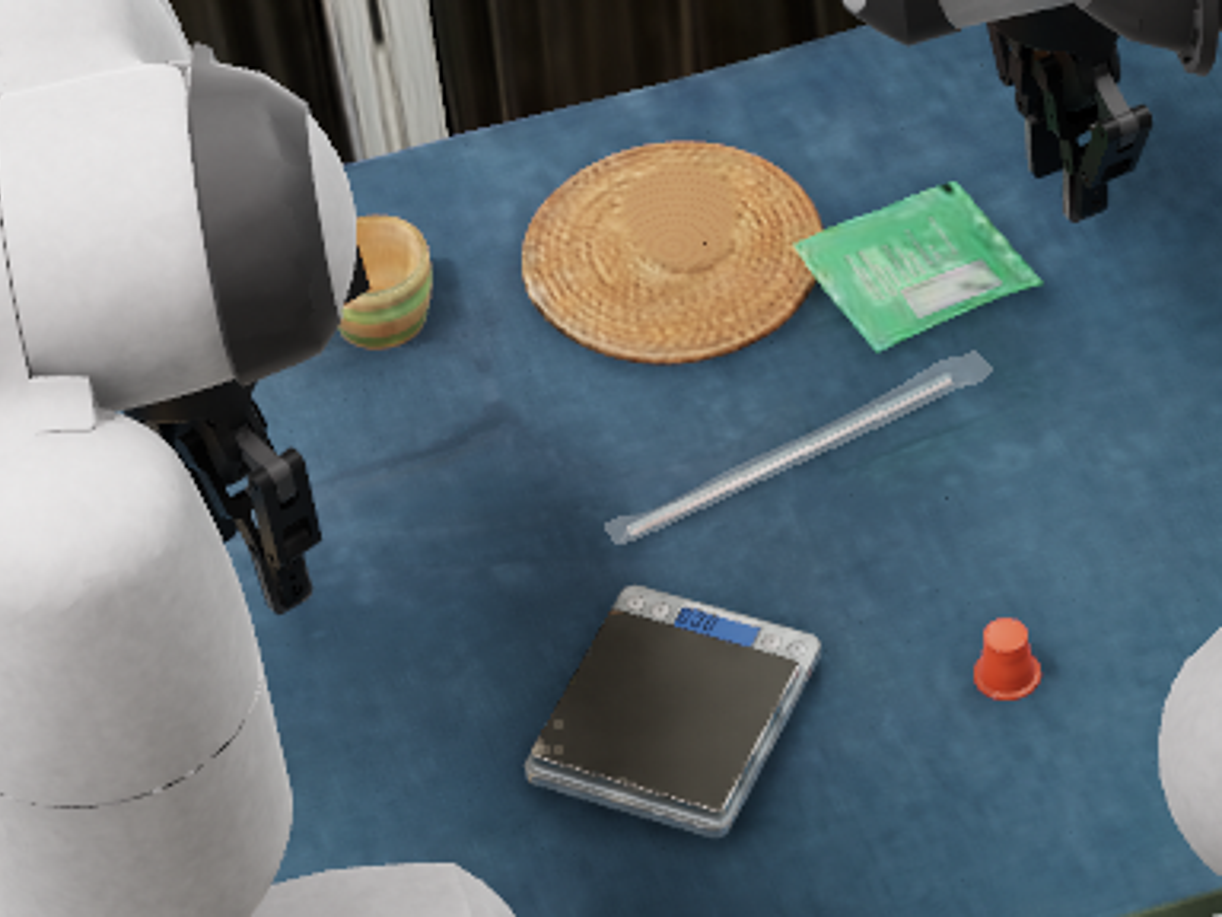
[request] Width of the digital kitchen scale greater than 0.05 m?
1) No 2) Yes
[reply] 2
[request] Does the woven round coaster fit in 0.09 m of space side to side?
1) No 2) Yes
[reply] 1
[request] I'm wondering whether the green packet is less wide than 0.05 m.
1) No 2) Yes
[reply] 1
